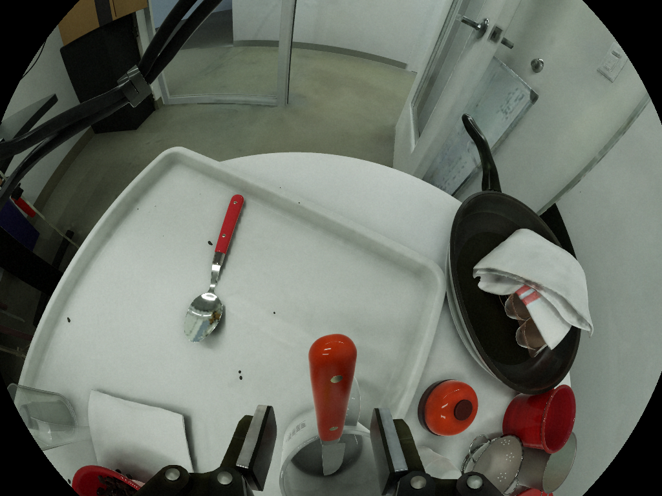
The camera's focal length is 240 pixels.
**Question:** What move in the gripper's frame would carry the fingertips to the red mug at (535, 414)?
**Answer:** The hand-frame displacement from the fingertips to the red mug at (535, 414) is 246 mm right, 126 mm down and 54 mm forward.

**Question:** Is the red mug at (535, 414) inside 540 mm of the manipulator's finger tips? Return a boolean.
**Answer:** true

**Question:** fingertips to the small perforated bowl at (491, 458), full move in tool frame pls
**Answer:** I'd say 212 mm right, 205 mm down and 58 mm forward.

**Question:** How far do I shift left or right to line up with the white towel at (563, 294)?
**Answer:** It comes to 284 mm right.

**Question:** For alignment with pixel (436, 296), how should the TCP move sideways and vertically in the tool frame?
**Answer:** Move 124 mm right and 2 mm up to align with pixel (436, 296).

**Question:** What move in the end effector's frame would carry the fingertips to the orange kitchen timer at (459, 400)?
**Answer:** In the end effector's own frame, reaching the orange kitchen timer at (459, 400) takes a move of 136 mm right, 89 mm down and 85 mm forward.

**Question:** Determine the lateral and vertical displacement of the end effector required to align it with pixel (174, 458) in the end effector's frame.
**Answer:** 154 mm left and 138 mm down in the gripper's frame.

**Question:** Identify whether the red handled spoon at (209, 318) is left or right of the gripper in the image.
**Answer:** The answer is left.

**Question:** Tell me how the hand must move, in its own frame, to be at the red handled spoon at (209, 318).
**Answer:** In the end effector's own frame, reaching the red handled spoon at (209, 318) takes a move of 123 mm left, 11 mm down and 130 mm forward.

